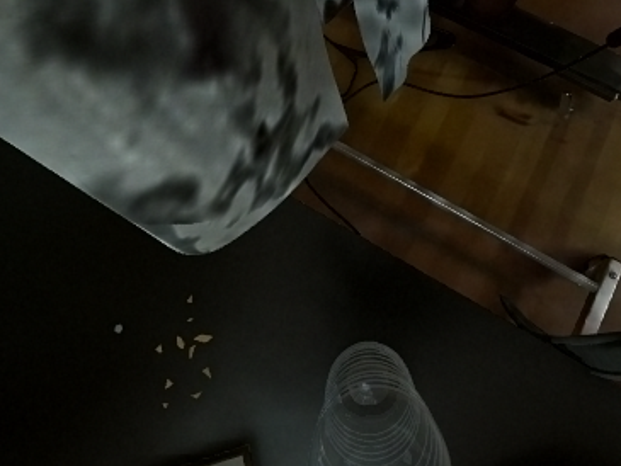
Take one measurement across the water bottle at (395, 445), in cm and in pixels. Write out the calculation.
Physical span ≈ 5.5 cm
Endpoints: (308, 457), (443, 439)
Span in the image = √((443 − 308)² + (457 − 439)²) = 136 px
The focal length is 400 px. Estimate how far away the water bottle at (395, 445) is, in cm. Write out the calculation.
Distance = focal length × physical span ÷ span in the image = 400 × 5.5 ÷ 136 = 16.2 cm
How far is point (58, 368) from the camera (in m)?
0.30
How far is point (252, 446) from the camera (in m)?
0.30
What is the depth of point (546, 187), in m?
0.81
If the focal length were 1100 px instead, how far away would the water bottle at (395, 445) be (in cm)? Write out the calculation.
Distance = focal length × physical span ÷ span in the image = 1100 × 5.5 ÷ 136 = 44.5 cm
